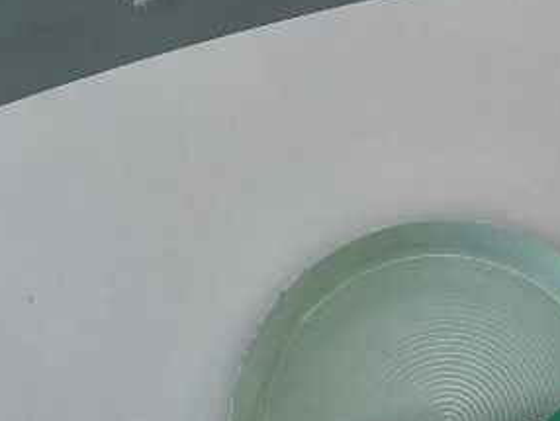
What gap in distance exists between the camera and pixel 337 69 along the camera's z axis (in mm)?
345

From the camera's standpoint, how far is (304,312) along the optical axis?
0.287m

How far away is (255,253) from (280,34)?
0.135 meters

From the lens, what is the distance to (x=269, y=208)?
0.314 metres

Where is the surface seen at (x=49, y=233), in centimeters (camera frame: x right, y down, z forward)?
(-12.2, 1.3, 31.8)

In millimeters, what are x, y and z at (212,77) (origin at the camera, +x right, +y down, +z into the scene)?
(-39, -75, 349)

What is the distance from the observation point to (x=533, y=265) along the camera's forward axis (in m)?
0.282

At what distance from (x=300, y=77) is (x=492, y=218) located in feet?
0.427

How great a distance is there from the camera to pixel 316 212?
31.1 cm

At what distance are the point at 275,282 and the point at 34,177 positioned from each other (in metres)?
0.148

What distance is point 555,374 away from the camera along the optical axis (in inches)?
10.45

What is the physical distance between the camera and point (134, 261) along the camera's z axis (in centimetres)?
30.8

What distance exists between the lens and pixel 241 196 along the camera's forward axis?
0.318m

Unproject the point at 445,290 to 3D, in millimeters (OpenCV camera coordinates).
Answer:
(77, 38, 287)

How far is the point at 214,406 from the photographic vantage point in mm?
277
